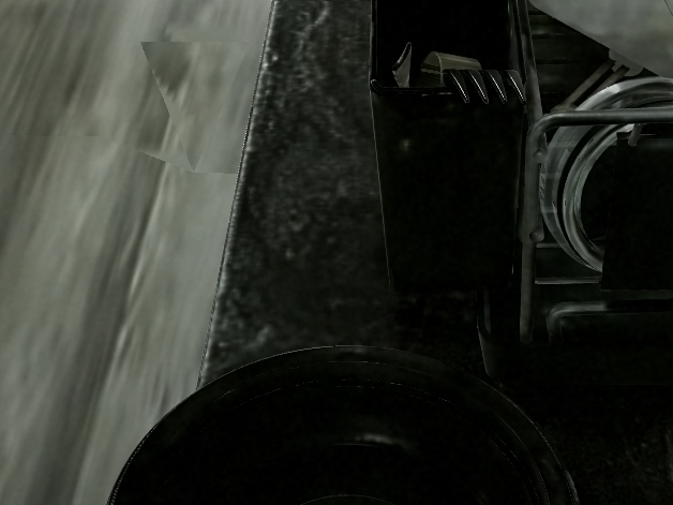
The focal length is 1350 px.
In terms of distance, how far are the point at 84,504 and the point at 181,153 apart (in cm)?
65.9

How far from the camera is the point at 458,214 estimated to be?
1.843 feet

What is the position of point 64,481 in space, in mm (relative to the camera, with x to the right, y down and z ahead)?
(-333, 281, 1662)

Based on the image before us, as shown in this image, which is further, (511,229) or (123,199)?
(123,199)

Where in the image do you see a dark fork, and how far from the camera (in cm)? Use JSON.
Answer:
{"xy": [512, 75], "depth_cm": 49.1}

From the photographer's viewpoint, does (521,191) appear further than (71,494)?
No

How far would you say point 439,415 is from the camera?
0.57m

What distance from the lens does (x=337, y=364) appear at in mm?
575

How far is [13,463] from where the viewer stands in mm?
1686

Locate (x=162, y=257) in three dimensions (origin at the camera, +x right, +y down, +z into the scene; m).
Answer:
(-0.249, 0.008, 1.940)

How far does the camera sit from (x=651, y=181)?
51.6 cm

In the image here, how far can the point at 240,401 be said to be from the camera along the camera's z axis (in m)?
0.57

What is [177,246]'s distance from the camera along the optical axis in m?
1.96

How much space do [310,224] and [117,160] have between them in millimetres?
1442

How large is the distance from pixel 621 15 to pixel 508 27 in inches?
4.09

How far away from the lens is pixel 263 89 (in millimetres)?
790

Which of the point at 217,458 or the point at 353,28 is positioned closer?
the point at 217,458

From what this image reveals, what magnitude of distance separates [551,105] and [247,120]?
57.14 inches
